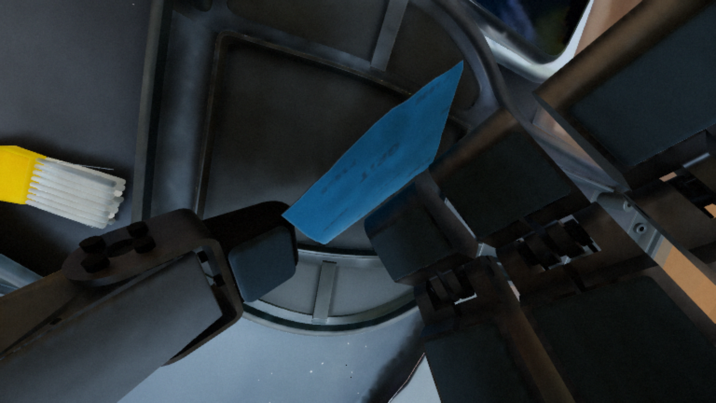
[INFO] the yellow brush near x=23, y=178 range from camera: 10.1 centimeters
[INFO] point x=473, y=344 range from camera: 6.2 centimeters
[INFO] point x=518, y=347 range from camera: 5.8 centimeters
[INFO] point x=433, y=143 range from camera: 11.8 centimeters
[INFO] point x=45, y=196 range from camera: 10.4 centimeters
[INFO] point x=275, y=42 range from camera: 11.1 centimeters
